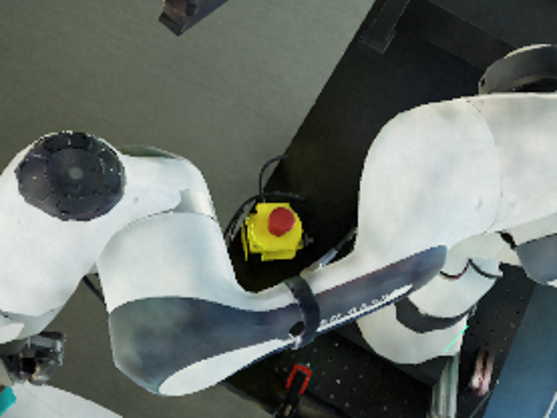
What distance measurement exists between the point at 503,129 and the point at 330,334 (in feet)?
2.652

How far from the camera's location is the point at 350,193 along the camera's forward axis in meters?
1.733

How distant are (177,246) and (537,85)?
0.370 metres

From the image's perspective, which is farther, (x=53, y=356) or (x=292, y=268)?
(x=292, y=268)

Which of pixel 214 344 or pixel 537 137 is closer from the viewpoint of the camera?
pixel 214 344

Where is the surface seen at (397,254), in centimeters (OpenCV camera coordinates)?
(8.6, 3.3, 78.9)

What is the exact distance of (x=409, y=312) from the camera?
1.458 m

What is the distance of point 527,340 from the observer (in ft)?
5.534

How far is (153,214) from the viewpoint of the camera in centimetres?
75.6

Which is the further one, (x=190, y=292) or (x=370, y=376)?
(x=370, y=376)

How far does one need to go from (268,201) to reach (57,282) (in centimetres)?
96.3

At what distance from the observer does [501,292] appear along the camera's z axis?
170.1cm

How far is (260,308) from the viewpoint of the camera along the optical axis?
752 mm

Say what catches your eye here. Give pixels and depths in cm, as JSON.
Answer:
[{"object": "emergency stop button", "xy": [266, 236], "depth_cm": 159.5}]

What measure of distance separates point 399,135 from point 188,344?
23.7 cm

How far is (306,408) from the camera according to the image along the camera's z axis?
1542mm

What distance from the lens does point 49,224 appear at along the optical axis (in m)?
0.687

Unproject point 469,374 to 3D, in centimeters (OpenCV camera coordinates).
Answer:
(28.4, 24.7, 161.2)
